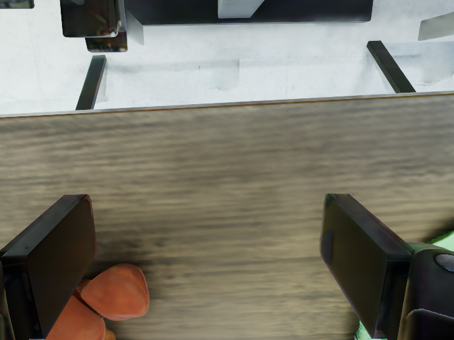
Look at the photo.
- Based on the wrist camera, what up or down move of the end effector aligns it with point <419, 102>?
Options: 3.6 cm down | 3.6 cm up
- 3.6 cm up
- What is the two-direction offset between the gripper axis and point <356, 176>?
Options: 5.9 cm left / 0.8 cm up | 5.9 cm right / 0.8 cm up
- 5.9 cm right / 0.8 cm up
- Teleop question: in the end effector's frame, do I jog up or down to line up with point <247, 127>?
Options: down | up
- up
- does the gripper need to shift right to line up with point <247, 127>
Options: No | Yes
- Yes
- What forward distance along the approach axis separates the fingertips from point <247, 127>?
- 1.7 cm
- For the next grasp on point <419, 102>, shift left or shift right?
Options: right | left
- right
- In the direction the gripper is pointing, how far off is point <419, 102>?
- 1.8 cm
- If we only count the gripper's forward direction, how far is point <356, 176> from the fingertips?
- 1.7 cm
